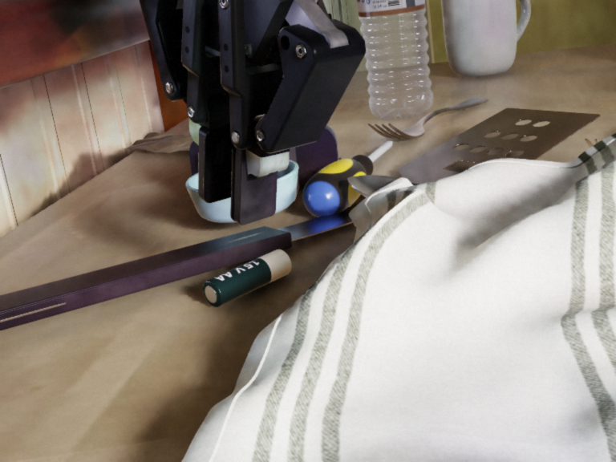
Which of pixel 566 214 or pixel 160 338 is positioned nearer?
pixel 566 214

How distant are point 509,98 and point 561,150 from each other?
0.747 feet

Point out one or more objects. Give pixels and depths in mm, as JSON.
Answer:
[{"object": "white mug", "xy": [479, 37], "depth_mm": 965}, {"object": "crumpled brown paper", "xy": [172, 139], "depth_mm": 851}, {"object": "battery", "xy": [249, 271], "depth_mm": 435}, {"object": "silver fork", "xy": [417, 130], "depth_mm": 743}, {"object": "clear plastic bottle", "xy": [393, 85], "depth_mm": 802}]

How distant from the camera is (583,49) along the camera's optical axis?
1.087 metres

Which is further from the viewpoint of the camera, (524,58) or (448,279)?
(524,58)

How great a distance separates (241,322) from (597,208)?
0.549 feet

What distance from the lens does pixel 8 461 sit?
314 mm

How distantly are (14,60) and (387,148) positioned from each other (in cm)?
34.2

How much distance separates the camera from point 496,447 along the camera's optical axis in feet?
0.869

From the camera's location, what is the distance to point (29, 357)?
0.402m

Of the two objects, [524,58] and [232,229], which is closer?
[232,229]

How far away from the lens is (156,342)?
39.8cm

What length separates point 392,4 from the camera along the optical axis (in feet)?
2.547

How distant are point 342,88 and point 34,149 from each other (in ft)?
1.614

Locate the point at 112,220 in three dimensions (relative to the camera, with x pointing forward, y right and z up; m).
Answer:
(0.613, -0.137, 0.008)

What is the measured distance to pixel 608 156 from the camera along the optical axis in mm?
468

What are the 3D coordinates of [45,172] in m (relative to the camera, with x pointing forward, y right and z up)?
(0.786, -0.236, 0.053)

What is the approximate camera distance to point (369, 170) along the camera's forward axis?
0.618 meters
